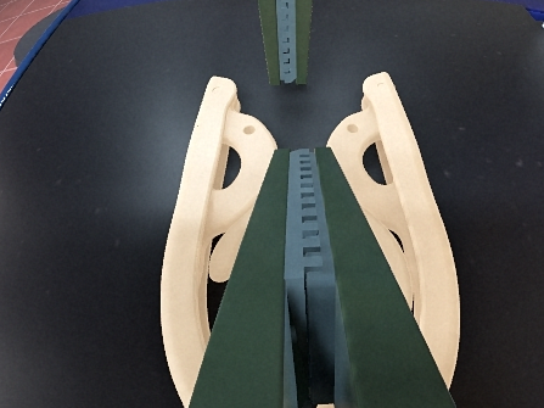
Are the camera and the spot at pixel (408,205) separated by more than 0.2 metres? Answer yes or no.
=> No.
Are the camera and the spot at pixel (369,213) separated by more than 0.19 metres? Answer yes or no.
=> No.
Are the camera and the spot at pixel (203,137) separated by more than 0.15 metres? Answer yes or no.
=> No.
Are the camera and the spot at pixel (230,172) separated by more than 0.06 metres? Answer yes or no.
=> Yes.
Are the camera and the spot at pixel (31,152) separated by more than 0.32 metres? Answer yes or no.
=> No.
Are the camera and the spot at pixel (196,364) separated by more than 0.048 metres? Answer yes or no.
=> Yes.
